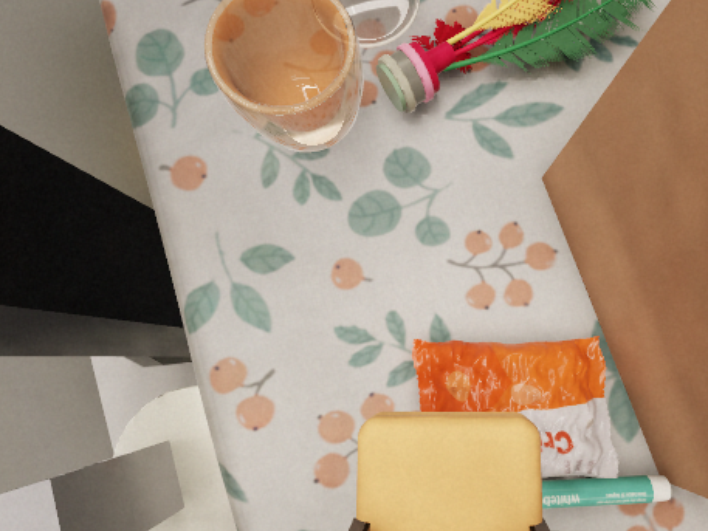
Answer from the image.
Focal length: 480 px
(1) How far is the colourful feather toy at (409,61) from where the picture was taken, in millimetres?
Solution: about 303 mm
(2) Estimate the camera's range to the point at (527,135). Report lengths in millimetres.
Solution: about 321 mm
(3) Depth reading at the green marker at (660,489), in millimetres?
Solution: about 251 mm
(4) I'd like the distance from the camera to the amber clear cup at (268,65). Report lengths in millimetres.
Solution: about 321 mm
